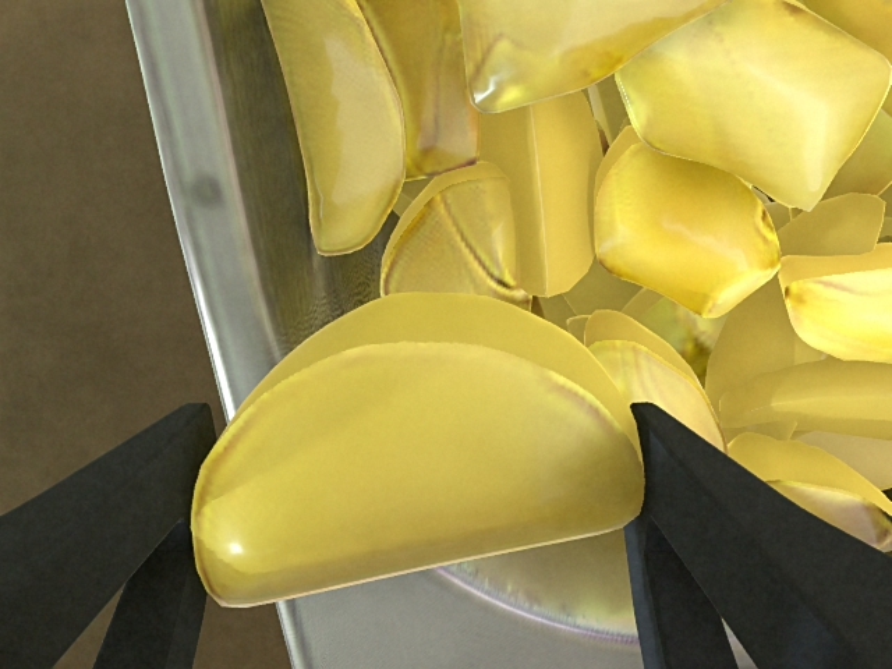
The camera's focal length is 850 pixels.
Question: Determine the length of the potato wedge at 516,449.
(A) 8 cm
(B) 5 cm
Answer: B

Question: how wide would u say the potato wedge at 516,449 is
(A) 3 cm
(B) 2 cm
Answer: A

Question: What is the depth value of the potato wedge at 516,449?
(A) 9 cm
(B) 5 cm
Answer: A

